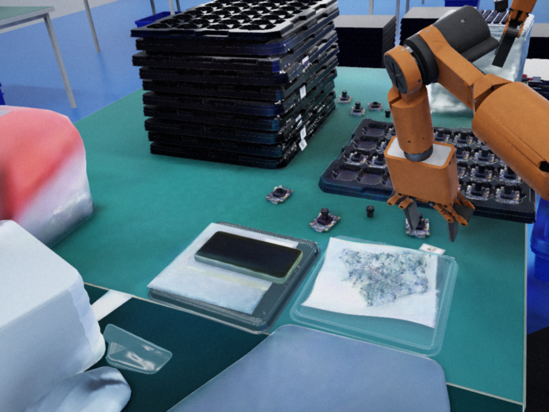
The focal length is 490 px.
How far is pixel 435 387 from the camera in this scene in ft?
1.87

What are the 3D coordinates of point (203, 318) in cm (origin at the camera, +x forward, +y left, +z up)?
(70.0, 10.1, -16.2)

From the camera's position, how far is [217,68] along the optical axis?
101.5cm

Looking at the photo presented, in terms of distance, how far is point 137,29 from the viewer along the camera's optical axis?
1.07 metres

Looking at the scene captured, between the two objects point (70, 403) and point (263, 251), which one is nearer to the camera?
point (70, 403)

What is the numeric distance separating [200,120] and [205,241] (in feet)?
1.22

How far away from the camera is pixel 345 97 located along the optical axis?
1.41m

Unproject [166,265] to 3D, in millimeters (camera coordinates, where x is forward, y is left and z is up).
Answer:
(814, 181, -99)

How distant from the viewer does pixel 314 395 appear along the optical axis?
1.856 feet

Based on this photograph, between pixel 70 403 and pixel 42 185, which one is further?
pixel 42 185

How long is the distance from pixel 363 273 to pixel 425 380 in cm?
20.1

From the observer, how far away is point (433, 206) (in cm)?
68.2

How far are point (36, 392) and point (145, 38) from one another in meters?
0.77

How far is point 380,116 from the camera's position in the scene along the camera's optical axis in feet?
4.26

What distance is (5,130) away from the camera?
0.78 metres

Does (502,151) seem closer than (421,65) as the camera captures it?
Yes

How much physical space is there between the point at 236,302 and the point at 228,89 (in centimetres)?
52.1
